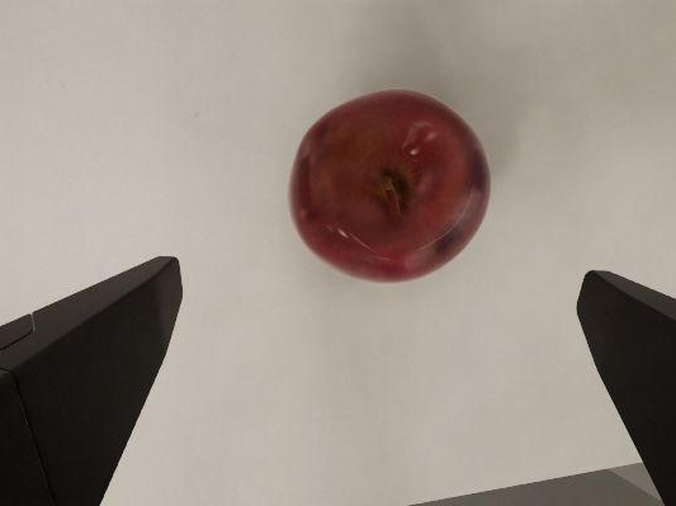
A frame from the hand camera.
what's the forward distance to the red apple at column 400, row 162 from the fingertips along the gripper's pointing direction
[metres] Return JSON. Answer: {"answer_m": 0.083}
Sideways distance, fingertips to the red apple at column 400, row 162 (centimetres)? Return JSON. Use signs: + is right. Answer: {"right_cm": 1.2}
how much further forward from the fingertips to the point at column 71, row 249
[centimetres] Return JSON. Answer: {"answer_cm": 13.0}
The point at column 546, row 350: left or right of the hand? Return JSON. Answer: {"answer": "right"}
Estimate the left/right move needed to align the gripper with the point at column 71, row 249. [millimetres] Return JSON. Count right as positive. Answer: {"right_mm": -143}
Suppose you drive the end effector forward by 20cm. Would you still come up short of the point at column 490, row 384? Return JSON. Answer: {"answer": false}
